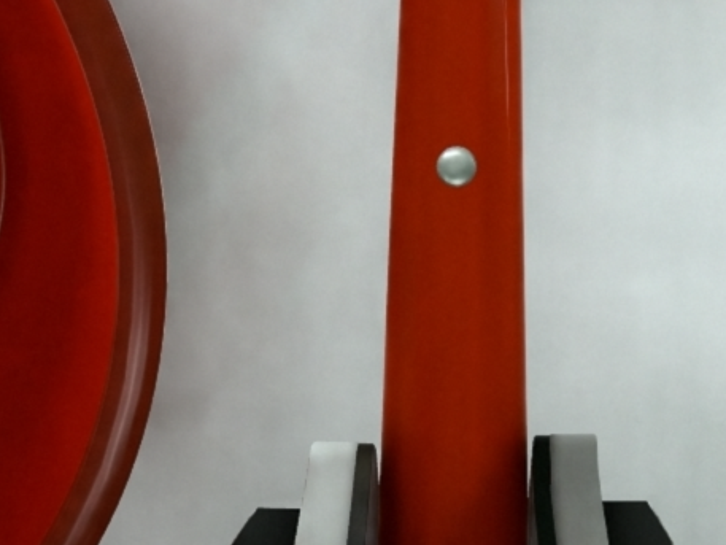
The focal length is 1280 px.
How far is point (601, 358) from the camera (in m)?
0.219
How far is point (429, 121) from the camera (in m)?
0.132
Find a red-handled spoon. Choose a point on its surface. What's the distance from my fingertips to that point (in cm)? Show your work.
Where the fingertips would meet: pixel (452, 490), depth ≈ 13.8 cm
Red-handled spoon: pixel (472, 304), depth ≈ 13.2 cm
Forward = object depth - fingertip depth = 13.2 - 13.8 = -0.6 cm
Right of the fingertips ≈ 0.2 cm
Down from the fingertips ≈ -2.1 cm
Straight-line distance = √(forward² + right² + down²) = √((-0.6)² + 0.2² + (-2.1)²) = 2.2 cm
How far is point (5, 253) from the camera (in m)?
0.208
